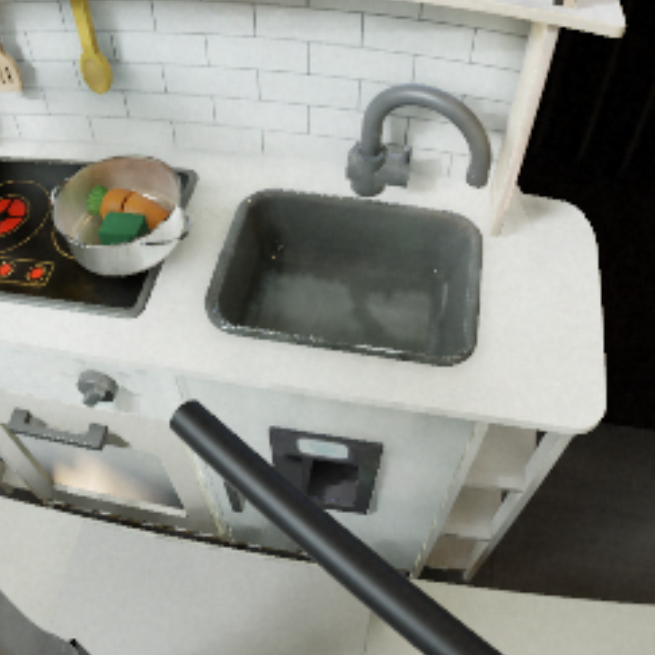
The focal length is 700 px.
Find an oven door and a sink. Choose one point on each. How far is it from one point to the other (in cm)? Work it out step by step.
Oven door: at (152, 462), depth ≈ 83.2 cm
Sink: at (359, 276), depth ≈ 71.0 cm
Gap in the image plane ≈ 32.3 cm
Depth gap = 83.2 − 71.0 = 12.2 cm
Straight-line distance = √(gap in the image plane² + depth gap²) = √(32.3² + 12.2²) = 34.5 cm
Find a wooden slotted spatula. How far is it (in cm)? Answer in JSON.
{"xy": [4, 74], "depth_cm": 63.8}
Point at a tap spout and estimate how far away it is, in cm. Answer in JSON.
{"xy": [483, 163], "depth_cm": 59.0}
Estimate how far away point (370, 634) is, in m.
0.581
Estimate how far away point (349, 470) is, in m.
0.813
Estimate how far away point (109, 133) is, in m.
0.725
